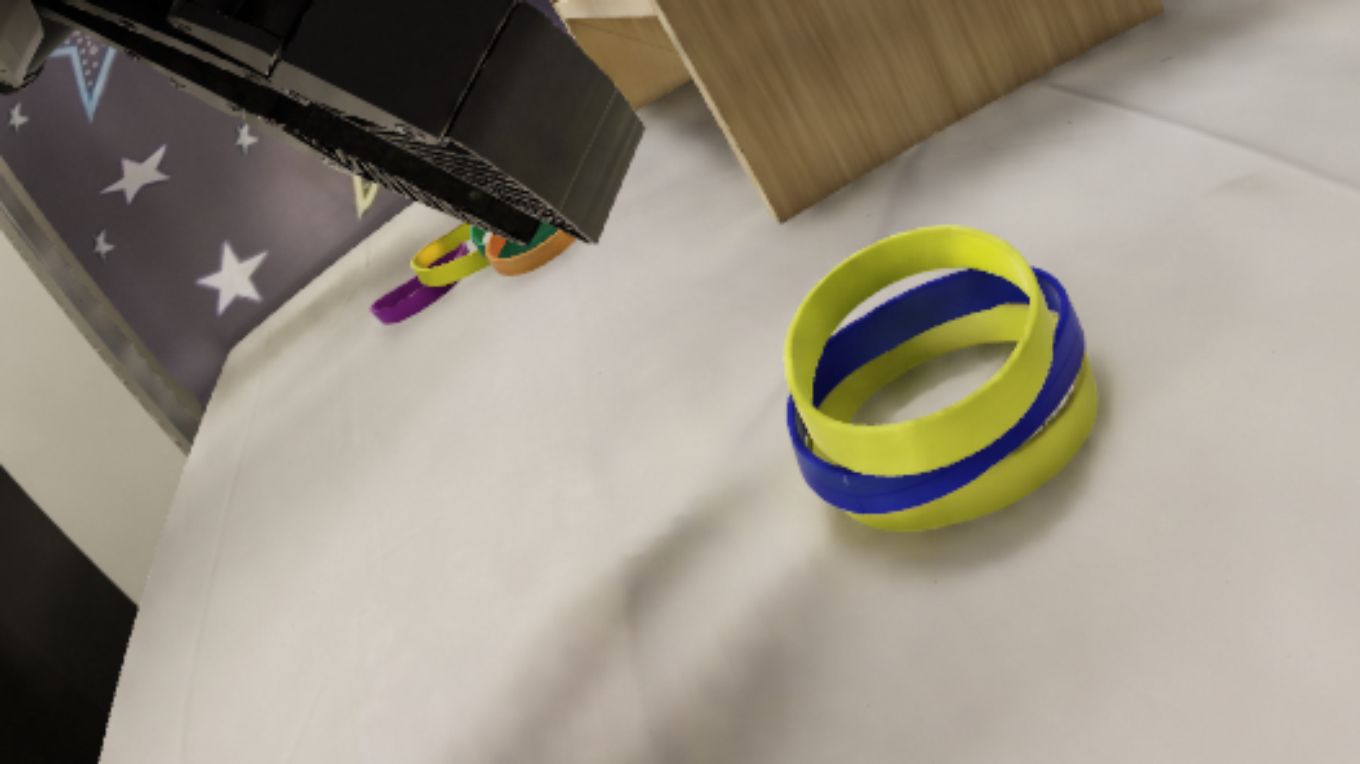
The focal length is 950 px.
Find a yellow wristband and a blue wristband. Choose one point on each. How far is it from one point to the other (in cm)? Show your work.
Yellow wristband: at (997, 414), depth ≈ 17.4 cm
Blue wristband: at (1067, 339), depth ≈ 18.9 cm
Offset in the image plane ≈ 2.5 cm
Depth offset = 18.9 - 17.4 = 1.5 cm
Total distance = √(offset in the image plane² + depth offset²) = √(2.5² + 1.5²) = 2.9 cm
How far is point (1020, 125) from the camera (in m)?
0.331
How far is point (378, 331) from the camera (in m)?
0.559
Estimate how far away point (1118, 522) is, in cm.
17.4
